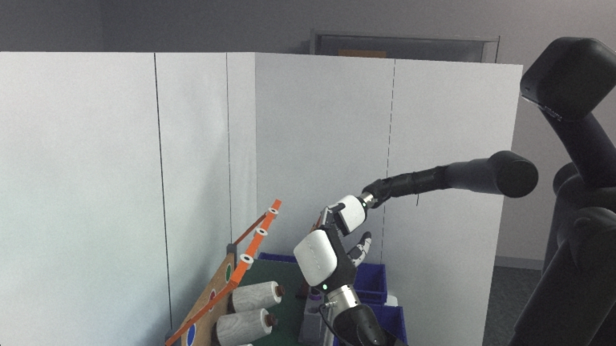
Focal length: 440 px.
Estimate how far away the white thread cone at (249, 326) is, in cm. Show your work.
Real span ~ 13.3 cm
Opposite edges: (215, 333), (275, 322)
Apparent span = sqrt((275 - 215)**2 + (333 - 322)**2) = 61 px
Distance = focal length * real span / apparent span = 440 * 13.3 / 61 = 95.9 cm
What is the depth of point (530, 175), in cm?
96.8
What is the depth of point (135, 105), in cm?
83.4
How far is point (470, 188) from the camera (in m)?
1.158
